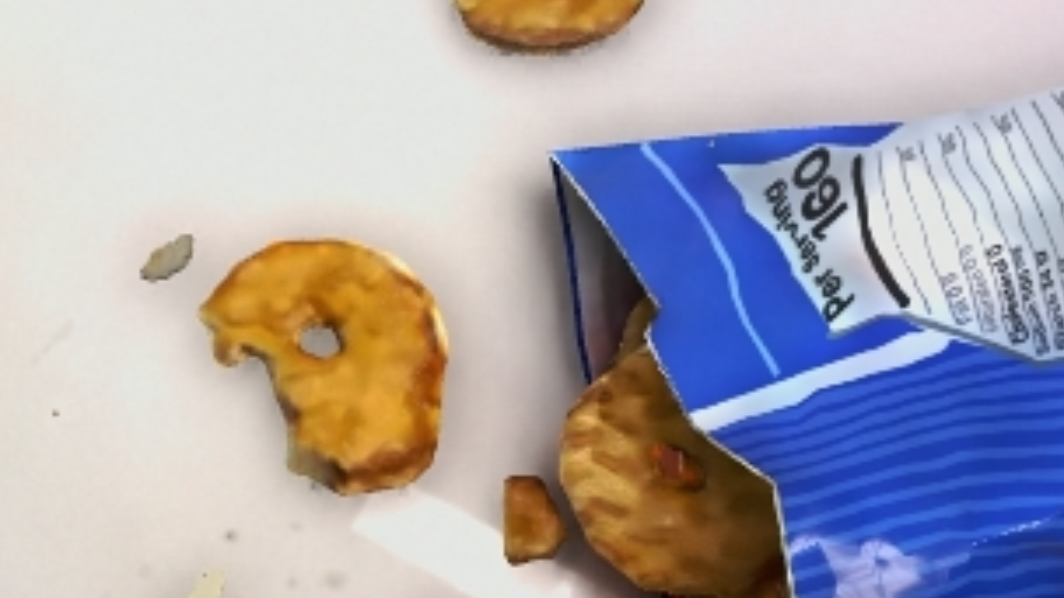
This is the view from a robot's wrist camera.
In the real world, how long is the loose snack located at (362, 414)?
4.4 centimeters.
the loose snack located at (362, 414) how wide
3.0 centimeters.
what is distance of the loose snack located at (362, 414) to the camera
23.1 centimeters.
